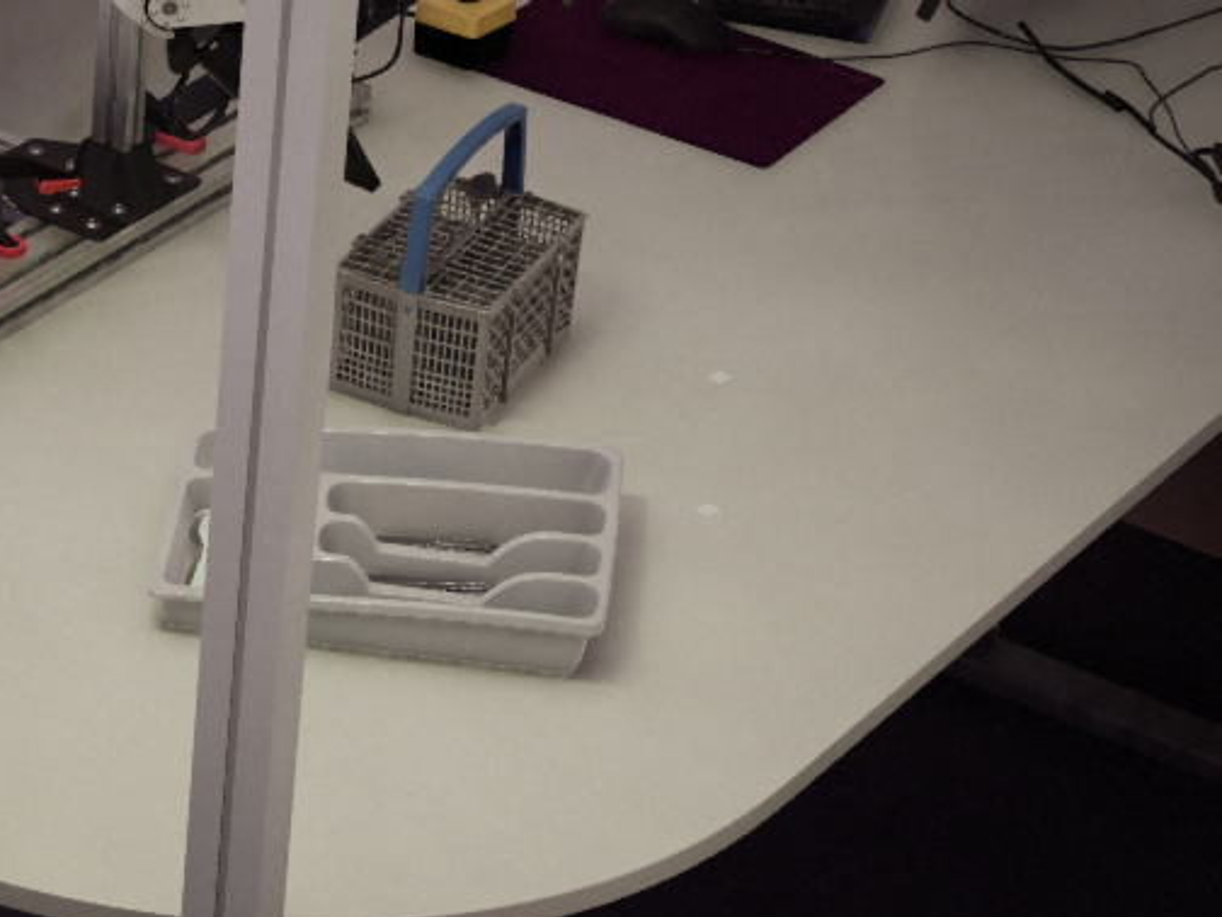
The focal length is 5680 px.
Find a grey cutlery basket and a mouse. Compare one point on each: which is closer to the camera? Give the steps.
Grey cutlery basket: at (425, 309), depth ≈ 476.8 cm
Mouse: at (667, 23), depth ≈ 549.0 cm
Depths: 476.8 < 549.0
Closer: grey cutlery basket
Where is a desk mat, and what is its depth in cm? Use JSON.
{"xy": [709, 103], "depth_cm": 540.3}
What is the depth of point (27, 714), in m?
4.365
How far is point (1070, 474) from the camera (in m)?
4.840
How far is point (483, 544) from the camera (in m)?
4.610
